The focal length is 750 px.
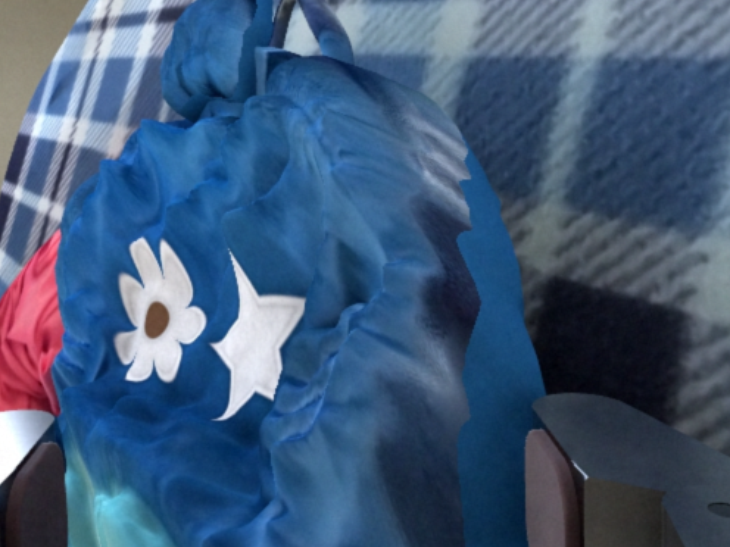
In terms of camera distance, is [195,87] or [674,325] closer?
[674,325]

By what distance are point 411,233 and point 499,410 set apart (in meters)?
0.049

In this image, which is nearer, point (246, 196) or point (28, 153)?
point (246, 196)

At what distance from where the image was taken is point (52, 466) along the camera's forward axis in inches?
6.09

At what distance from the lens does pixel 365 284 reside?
0.682 feet

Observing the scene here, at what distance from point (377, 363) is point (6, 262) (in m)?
0.542

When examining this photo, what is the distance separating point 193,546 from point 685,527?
0.421 feet

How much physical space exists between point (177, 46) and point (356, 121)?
4.13 inches

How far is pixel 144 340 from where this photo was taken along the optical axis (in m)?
0.299

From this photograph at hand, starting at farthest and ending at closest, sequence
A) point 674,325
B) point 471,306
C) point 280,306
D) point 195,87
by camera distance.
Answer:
1. point 195,87
2. point 280,306
3. point 674,325
4. point 471,306

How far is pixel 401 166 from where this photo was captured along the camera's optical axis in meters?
0.205

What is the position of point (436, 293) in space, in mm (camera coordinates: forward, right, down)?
(188, 18, 5)

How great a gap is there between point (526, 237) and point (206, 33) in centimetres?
13.1

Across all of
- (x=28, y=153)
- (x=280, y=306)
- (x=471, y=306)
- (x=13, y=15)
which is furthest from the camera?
(x=13, y=15)

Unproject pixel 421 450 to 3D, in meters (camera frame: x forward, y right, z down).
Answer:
(0.175, 0.013, 0.040)

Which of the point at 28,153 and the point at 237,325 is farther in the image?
the point at 28,153

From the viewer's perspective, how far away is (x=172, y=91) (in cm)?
28.5

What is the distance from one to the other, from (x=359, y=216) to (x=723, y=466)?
10.3 cm

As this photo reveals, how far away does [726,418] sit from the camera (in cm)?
19.7

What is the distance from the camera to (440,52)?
29.4cm

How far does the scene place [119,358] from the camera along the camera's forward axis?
1.024ft

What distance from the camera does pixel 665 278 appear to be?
0.702 ft

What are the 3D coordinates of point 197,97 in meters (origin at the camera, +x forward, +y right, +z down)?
(0.283, -0.065, -0.068)
